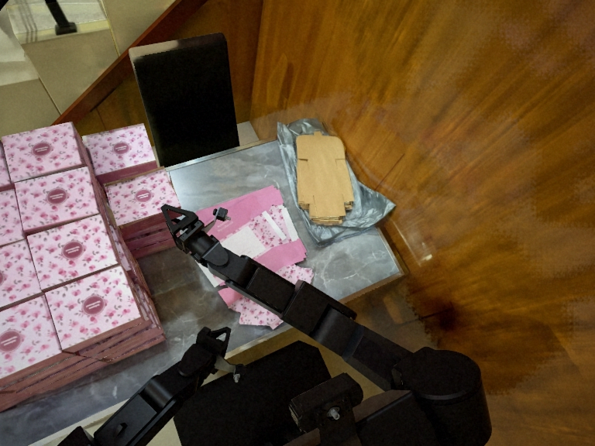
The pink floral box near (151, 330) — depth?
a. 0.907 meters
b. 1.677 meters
a
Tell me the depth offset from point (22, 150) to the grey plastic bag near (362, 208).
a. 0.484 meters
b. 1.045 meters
a
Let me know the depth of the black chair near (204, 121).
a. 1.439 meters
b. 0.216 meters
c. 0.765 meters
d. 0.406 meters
a
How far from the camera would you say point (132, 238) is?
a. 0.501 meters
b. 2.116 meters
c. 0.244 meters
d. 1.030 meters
d
